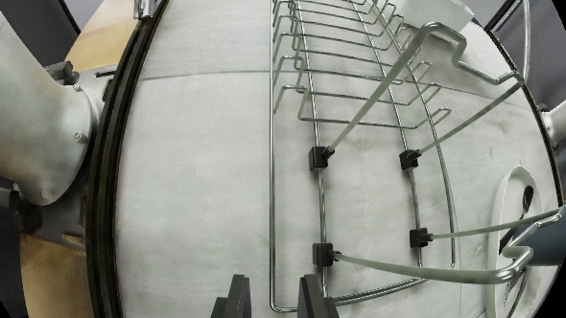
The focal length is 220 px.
(1) How much left-right adjustment before the fingers are lined up with the wire dish rack near 316,153 (m)?
Solution: right: 0.029
(2) gripper pushed 0.1 m where it points... still short of the wire dish rack near 316,153? Return a boolean.
Solution: false
(3) whats the distance to the spot at 95,85 from the gripper fingers
(Unit: m) Just the number.
Solution: 0.245
